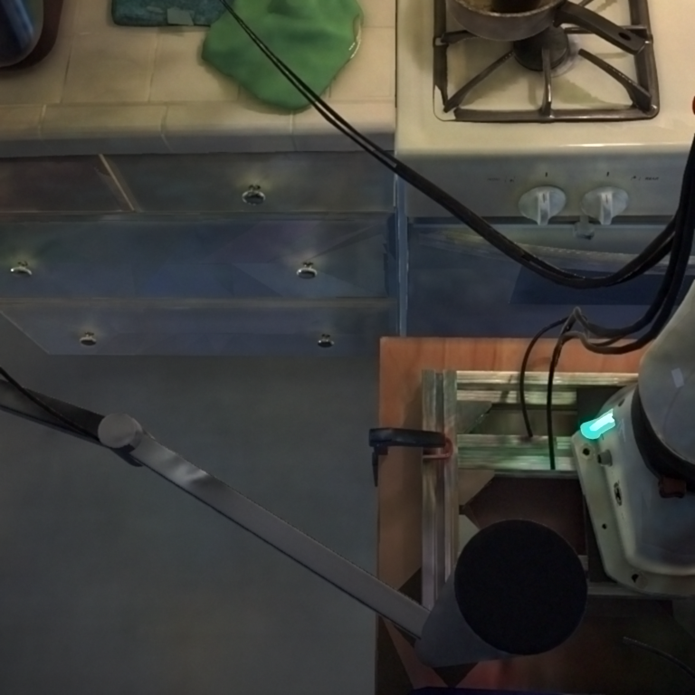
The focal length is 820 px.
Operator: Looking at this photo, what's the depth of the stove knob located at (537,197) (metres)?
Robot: 0.99
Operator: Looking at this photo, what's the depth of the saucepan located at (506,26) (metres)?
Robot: 0.95
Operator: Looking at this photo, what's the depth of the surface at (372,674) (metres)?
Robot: 1.62
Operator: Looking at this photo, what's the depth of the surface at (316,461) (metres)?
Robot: 1.77
